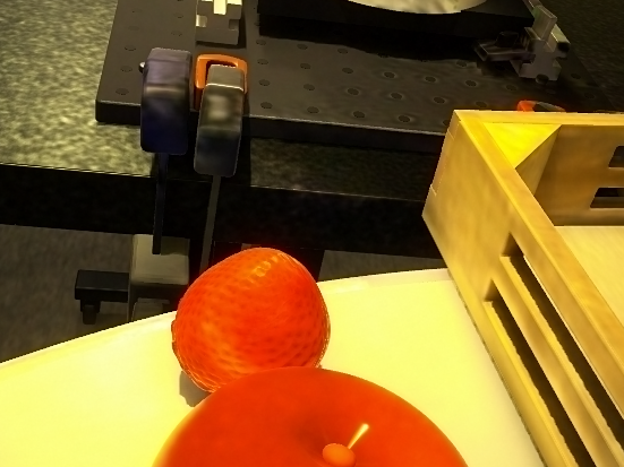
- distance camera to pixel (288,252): 75.8 centimeters
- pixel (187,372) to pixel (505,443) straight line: 9.9 centimeters
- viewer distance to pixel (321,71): 49.0 centimeters
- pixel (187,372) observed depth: 23.9 centimeters
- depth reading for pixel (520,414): 26.6 centimeters
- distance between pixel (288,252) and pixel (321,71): 29.2 centimeters
